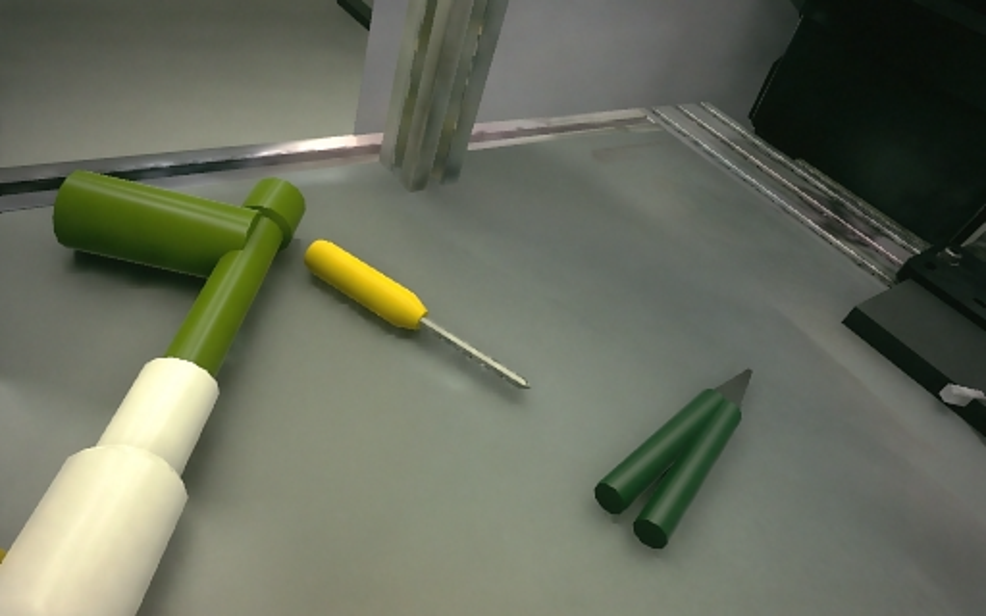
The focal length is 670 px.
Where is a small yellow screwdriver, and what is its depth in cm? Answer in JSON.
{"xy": [391, 305], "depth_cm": 24.5}
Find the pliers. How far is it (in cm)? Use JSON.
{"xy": [717, 407], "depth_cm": 24.9}
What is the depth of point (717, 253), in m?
0.351
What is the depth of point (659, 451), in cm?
22.5
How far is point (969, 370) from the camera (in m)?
0.312
